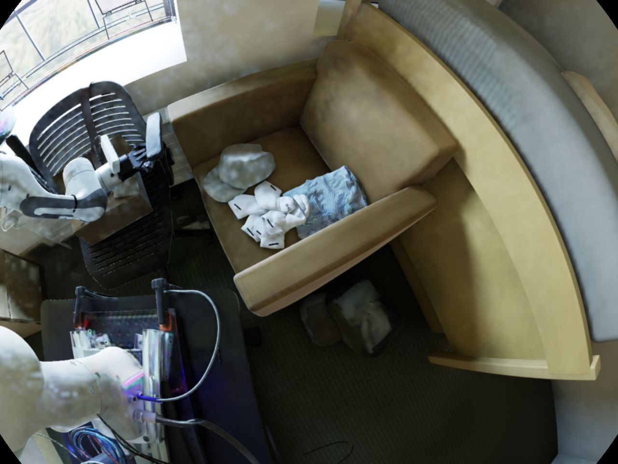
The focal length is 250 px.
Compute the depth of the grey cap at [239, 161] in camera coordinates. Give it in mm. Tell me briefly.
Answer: Depth: 832 millimetres.
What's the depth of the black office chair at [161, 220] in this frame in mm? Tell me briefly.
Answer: About 830 millimetres from the camera.
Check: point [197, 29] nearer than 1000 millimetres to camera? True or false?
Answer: true
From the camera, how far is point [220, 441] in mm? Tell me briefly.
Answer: Point [220, 441] sits about 403 millimetres away.
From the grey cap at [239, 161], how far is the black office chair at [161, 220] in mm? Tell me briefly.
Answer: Best guess: 363 millimetres.
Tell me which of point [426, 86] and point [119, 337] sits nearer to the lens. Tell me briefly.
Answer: Point [119, 337] is nearer the lens.
